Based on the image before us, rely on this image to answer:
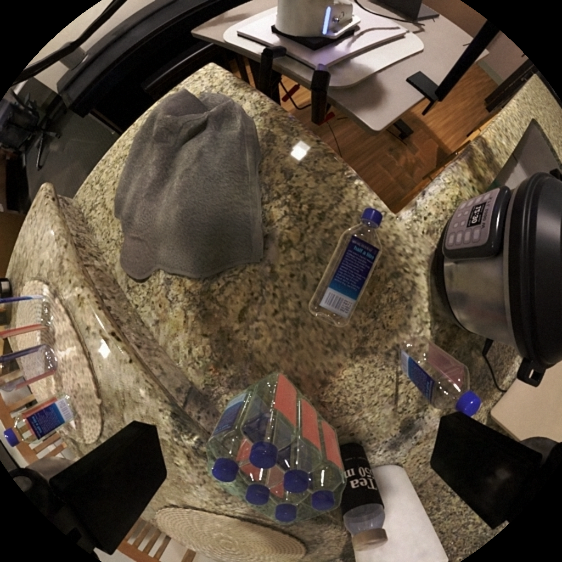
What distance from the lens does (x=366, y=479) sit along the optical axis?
10.22 inches

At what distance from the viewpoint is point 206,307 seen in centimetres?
37.5

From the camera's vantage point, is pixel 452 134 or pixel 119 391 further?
pixel 452 134

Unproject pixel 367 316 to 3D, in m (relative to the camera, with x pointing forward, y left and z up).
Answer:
(0.359, -0.144, -0.059)

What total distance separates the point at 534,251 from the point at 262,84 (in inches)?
23.17

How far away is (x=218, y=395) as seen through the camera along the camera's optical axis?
1.249 ft

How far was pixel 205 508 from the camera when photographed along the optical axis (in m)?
0.28

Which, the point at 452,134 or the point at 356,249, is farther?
the point at 452,134

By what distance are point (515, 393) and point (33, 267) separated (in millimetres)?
1154

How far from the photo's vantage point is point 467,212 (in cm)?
24.8

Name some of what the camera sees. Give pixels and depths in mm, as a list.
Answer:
- round woven placemat (200,526): 276 mm
- water bottle (37,360): 228 mm
- grey towel (195,149): 312 mm

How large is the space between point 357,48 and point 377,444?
878 millimetres

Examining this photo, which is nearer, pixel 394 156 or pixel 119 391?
pixel 119 391

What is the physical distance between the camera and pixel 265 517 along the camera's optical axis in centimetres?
26.8

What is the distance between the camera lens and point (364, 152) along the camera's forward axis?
3.808 feet

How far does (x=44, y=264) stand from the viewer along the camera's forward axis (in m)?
0.28

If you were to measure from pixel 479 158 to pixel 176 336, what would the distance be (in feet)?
2.44

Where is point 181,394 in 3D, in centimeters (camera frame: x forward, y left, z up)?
(33.7, 17.2, -19.5)
